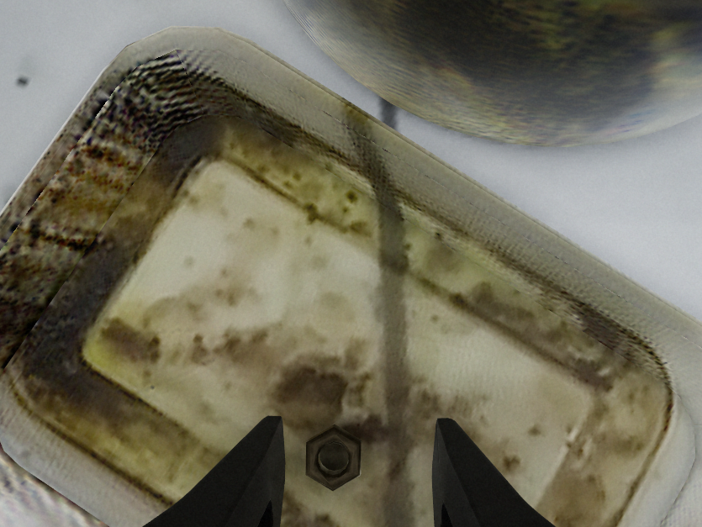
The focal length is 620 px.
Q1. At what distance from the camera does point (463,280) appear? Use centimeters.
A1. About 15.4 centimeters.

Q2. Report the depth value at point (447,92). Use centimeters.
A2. About 13.5 centimeters.

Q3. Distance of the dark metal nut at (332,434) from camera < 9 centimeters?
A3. No.

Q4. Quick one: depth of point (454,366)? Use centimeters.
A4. About 15.1 centimeters.

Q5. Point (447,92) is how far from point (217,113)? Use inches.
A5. About 2.4 inches.

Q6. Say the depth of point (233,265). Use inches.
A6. About 6.1 inches.

